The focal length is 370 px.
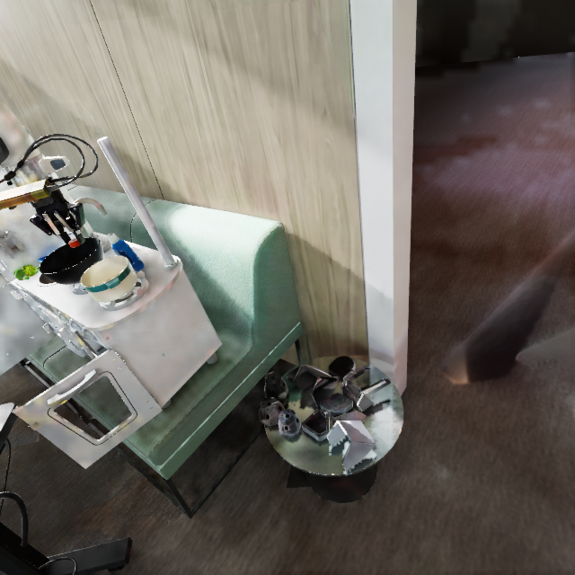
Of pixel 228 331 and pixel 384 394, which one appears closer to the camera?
pixel 384 394

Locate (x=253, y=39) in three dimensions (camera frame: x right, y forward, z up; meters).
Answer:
(-0.091, 1.014, 0.670)

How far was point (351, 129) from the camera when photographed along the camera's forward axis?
3.239 feet

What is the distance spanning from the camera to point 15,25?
1671mm

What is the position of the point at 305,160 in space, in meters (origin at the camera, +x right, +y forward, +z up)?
(0.055, 1.129, 0.383)

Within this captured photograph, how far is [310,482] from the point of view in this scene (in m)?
1.351

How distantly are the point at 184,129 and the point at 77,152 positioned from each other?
95.2 cm

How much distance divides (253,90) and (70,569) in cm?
158.3

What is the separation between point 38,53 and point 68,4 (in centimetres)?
43.4

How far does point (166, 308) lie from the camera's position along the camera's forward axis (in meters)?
1.094

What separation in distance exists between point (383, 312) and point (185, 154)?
0.955 m

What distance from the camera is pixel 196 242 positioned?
4.639ft

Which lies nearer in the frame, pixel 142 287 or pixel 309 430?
pixel 142 287

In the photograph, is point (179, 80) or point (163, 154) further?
point (163, 154)

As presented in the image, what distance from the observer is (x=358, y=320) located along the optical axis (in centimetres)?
137.9

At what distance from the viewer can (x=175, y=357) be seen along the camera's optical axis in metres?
1.163

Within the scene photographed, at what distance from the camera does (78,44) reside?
1.477 metres
